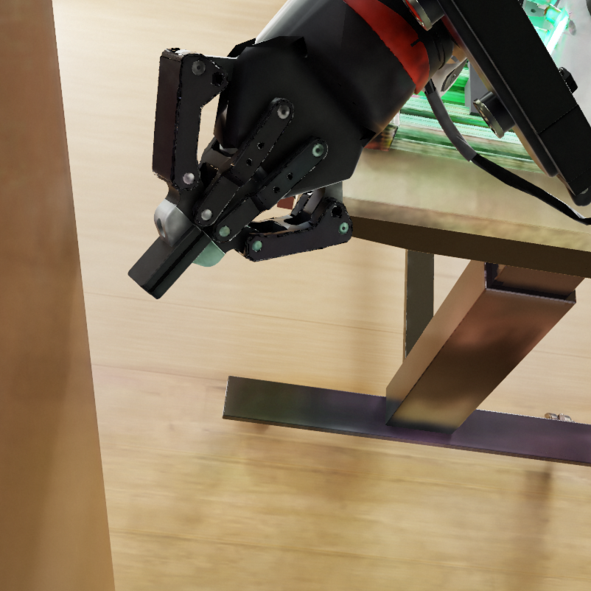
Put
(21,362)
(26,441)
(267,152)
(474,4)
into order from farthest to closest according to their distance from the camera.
(267,152), (474,4), (26,441), (21,362)

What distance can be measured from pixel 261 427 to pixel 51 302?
123.8 cm

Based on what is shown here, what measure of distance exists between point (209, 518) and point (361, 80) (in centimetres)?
116.8

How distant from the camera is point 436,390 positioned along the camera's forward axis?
1.332 m

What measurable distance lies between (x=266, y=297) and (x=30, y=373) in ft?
4.495

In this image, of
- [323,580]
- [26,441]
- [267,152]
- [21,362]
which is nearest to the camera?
[21,362]

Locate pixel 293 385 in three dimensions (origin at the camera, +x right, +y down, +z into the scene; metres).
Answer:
(-0.003, 0.149, 1.481)

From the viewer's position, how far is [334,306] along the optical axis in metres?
1.687

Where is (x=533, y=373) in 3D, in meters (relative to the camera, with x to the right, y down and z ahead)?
(0.445, 0.147, 1.683)

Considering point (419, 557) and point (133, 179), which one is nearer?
point (419, 557)

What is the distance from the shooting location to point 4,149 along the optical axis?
228 millimetres

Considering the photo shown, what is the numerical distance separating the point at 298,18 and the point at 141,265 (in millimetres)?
132

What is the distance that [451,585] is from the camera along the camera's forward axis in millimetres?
1465

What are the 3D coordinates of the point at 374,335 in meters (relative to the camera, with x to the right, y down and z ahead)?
(0.147, 0.075, 1.670)

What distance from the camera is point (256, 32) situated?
6.554 ft

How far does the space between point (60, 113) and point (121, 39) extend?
67.77 inches

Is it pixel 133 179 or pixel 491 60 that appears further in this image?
pixel 133 179

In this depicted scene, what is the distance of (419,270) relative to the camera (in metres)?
1.633

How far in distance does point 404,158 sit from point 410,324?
69.9 centimetres

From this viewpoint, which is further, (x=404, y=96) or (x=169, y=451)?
(x=169, y=451)

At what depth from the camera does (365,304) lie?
1.699 m

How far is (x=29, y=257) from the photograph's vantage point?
0.277m

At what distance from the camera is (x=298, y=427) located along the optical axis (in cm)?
145.7
